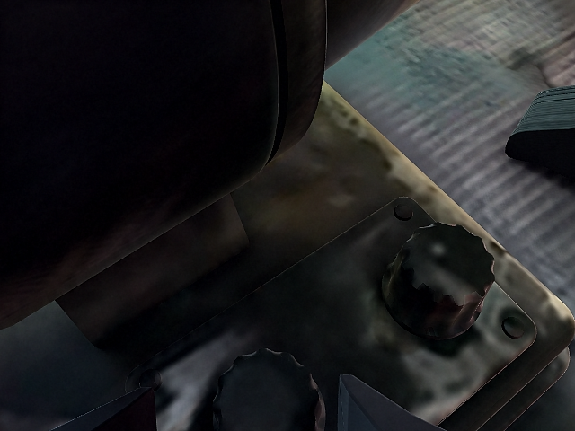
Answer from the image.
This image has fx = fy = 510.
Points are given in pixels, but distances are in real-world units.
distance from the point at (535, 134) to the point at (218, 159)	0.20 m.
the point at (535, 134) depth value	0.24 m.
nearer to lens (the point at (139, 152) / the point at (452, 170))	The point at (139, 152).
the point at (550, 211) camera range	0.25 m.
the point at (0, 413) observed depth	0.14 m.
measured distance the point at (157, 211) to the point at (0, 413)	0.10 m.
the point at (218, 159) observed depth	0.08 m.
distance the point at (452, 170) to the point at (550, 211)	0.05 m.
